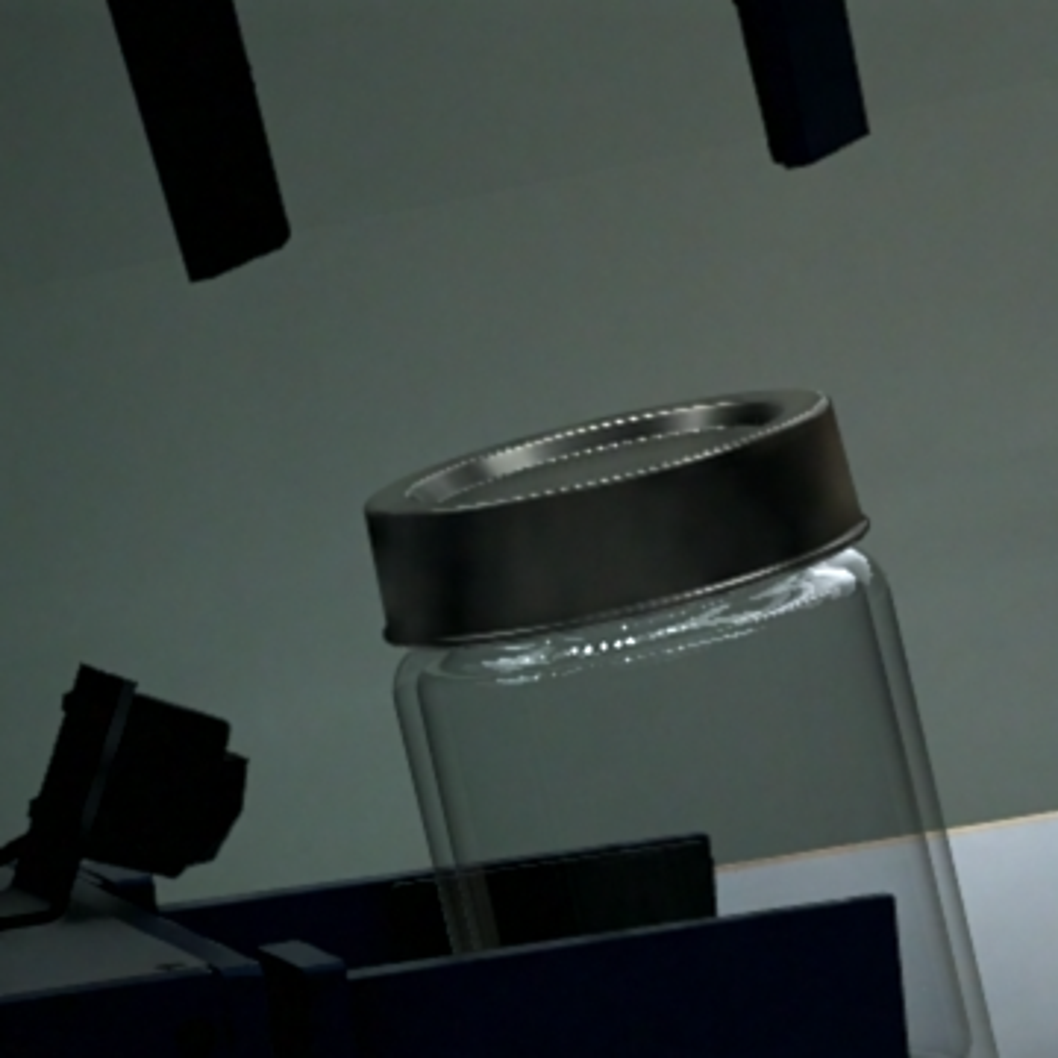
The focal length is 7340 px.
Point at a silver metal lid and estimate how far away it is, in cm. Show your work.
Pixel: (659, 551)
Edge pixels: (376, 572), (848, 467)
Apparent size = √((848 - 376)² + (572 - 467)²) = 484 px
Real size ≈ 7.0 cm
Distance = focal length × real size / apparent size = 7340 × 7.0 / 484 = 106.2 cm
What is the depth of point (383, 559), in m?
1.065
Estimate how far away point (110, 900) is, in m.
1.057
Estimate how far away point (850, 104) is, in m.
1.063
